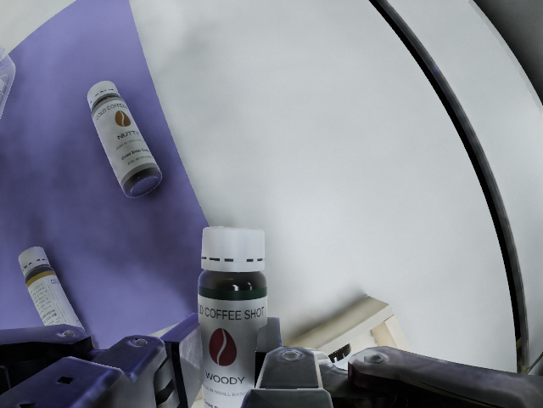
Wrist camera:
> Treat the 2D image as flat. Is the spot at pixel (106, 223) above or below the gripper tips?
Above.
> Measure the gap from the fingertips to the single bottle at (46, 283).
Approximately 12.6 cm.
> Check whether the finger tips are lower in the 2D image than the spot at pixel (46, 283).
Yes.
